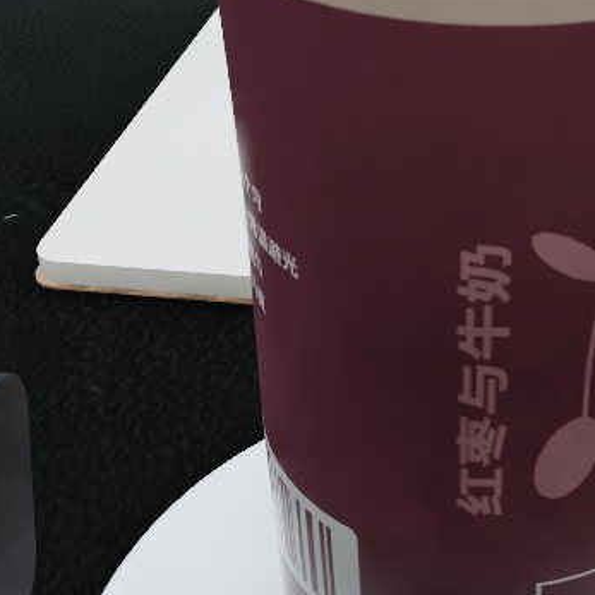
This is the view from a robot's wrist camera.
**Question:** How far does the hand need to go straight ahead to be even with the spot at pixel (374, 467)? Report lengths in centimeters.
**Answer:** The spot at pixel (374, 467): 1.2cm.

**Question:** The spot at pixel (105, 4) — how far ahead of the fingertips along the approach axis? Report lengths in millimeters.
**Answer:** Looks like 296mm.

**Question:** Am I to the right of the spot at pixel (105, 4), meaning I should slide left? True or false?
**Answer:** true

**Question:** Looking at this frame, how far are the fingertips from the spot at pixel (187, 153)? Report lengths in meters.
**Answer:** The fingertips are 0.203m from the spot at pixel (187, 153).

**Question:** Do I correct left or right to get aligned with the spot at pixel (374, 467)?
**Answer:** Left, judging by the image.

